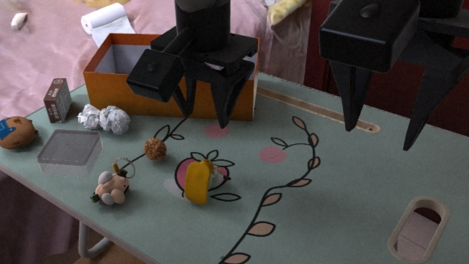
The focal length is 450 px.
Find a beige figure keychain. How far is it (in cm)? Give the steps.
Position in the image: (109, 191)
Edge pixels: (105, 205), (126, 157)
Span in the image = sqrt((126 - 105)^2 + (205 - 157)^2) = 52 px
Actual span: about 6.1 cm
Distance = focal length * actual span / span in the image = 450 * 6.1 / 52 = 52.8 cm
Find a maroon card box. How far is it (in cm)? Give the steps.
Position in the image: (61, 95)
Edge pixels: (52, 81), (63, 121)
Span in the image = sqrt((63 - 52)^2 + (121 - 81)^2) = 41 px
Actual span: about 6.5 cm
Distance = focal length * actual span / span in the image = 450 * 6.5 / 41 = 71.3 cm
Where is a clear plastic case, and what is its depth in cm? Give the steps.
Position in the image: (54, 159)
Edge pixels: (40, 151), (99, 154)
Span in the image = sqrt((99 - 40)^2 + (154 - 151)^2) = 59 px
Actual span: about 7.4 cm
Distance = focal length * actual span / span in the image = 450 * 7.4 / 59 = 56.4 cm
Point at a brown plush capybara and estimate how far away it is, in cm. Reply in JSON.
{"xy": [13, 132], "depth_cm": 60.7}
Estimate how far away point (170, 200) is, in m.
0.538
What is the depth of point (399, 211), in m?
0.508
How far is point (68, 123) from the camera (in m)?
0.671
